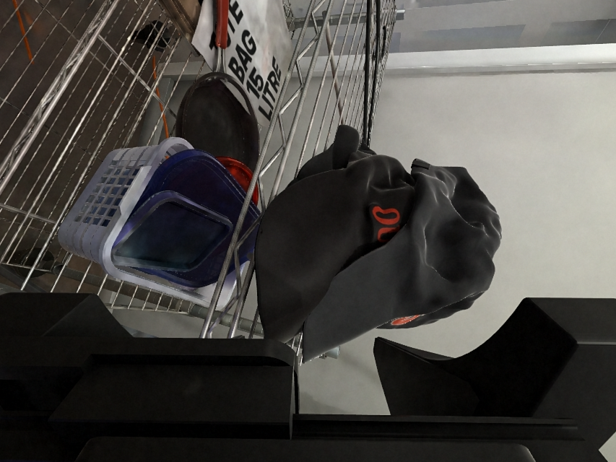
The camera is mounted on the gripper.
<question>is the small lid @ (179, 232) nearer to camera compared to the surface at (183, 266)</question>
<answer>yes</answer>
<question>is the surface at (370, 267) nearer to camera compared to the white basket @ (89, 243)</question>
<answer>yes</answer>
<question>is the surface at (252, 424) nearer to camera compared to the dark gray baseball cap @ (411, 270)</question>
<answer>yes</answer>
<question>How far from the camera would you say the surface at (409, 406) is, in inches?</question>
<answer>Somewhere near 4.1 inches.</answer>
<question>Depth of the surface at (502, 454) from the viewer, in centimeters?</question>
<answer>2.8 centimeters or so.</answer>
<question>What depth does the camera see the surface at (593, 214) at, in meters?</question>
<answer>The depth is 0.709 meters.</answer>
